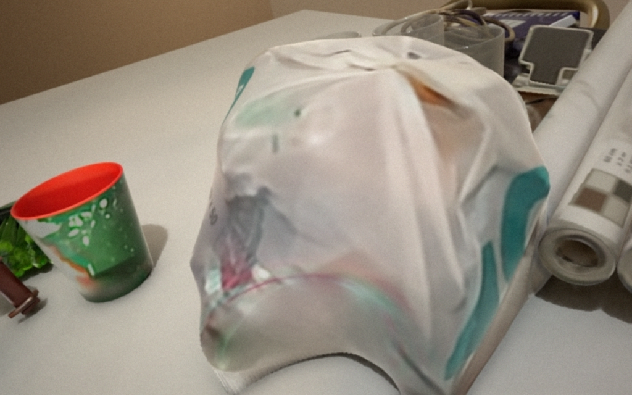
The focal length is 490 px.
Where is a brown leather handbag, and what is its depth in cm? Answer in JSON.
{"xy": [12, 289], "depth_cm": 40.8}
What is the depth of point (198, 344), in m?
0.33
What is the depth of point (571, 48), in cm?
53.6
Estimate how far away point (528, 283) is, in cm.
29.3
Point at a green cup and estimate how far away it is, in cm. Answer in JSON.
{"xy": [107, 232], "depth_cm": 37.4}
